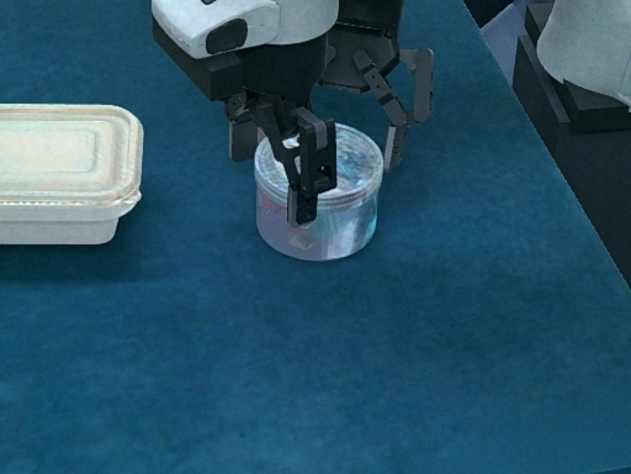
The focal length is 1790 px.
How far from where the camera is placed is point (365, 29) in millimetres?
1447

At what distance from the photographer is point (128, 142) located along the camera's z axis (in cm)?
142.0

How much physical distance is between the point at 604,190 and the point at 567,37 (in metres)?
0.15

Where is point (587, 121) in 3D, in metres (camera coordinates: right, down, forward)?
(0.236, -0.100, 1.557)

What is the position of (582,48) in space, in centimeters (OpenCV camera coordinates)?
(23.3, -16.4, 156.2)

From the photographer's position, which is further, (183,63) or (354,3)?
(354,3)

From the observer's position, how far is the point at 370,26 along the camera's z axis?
4.694ft

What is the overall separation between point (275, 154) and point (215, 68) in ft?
0.38

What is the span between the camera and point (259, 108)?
1318 mm

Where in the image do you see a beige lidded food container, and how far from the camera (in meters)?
[58,222], 1.389 meters

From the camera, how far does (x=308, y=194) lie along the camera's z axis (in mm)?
1307

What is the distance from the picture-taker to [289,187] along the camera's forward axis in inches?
52.57

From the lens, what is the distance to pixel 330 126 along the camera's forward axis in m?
1.29

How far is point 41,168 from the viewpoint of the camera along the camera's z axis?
4.541 feet

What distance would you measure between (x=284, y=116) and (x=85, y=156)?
183 mm

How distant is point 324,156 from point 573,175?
0.39 meters

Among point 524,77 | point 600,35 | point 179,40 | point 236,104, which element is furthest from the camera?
point 524,77

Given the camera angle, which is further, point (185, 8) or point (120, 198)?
point (120, 198)
